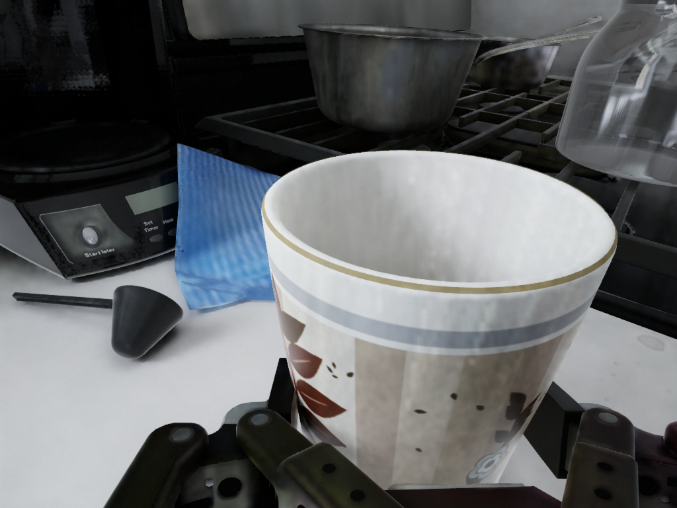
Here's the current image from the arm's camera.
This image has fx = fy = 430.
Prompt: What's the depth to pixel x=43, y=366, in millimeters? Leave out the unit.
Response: 211

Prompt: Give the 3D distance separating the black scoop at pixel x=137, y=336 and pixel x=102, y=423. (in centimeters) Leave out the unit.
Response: 4.0

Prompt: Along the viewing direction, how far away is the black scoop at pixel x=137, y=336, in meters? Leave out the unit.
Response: 0.208

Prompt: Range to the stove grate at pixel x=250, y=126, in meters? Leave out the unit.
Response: 0.466

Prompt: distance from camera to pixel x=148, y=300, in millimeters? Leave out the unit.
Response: 211

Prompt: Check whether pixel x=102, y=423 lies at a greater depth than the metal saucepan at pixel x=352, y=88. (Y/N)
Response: N

